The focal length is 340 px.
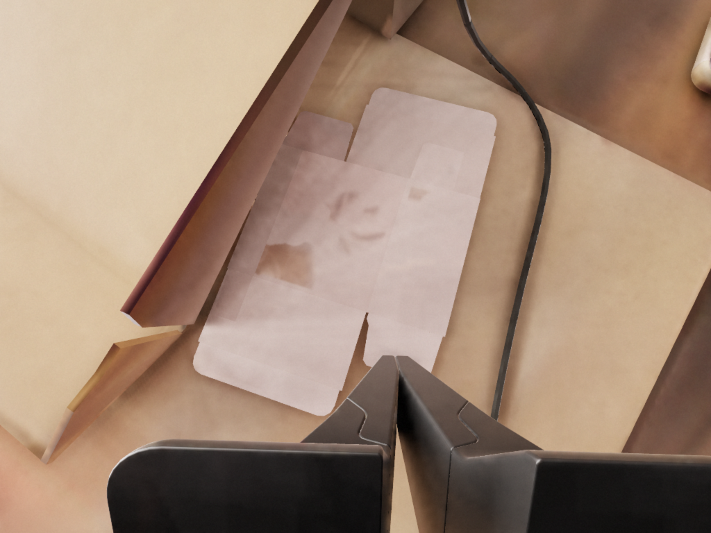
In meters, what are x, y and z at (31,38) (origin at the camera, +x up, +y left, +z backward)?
(0.133, 0.188, -0.197)

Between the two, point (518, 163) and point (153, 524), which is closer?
point (153, 524)

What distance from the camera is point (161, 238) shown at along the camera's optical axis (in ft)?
0.597

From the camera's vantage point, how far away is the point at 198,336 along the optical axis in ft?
0.604

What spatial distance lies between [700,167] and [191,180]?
295mm

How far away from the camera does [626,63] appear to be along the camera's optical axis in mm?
222

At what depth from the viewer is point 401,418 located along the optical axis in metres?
0.089

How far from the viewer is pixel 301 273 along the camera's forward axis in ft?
0.616

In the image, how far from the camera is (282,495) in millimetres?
35

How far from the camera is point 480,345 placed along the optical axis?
0.587 ft

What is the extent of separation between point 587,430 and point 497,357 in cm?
5.4

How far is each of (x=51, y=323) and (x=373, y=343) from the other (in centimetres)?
16.6

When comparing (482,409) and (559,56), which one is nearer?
(482,409)

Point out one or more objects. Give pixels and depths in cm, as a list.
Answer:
- flattened small box (357, 253): 18.9 cm
- black cable (532, 243): 18.5 cm

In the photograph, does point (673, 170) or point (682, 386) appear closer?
point (682, 386)

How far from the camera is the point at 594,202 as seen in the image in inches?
7.68

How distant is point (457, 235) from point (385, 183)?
0.052 metres

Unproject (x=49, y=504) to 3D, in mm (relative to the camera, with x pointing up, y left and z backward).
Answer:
(-118, 152, -167)
